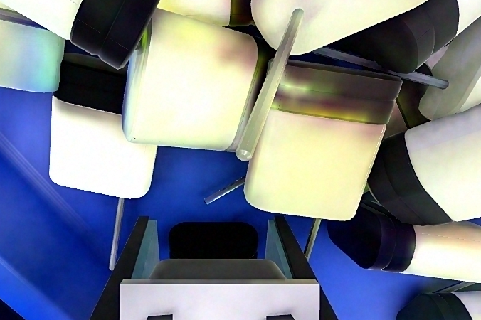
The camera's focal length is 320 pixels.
What's the approach distance from the fingertips to pixel 372,300? 1.6 cm
How far does pixel 372,300 sit to either side of the jaws? Right 8.6 cm
Up or down in the image to point at pixel 372,300? Down
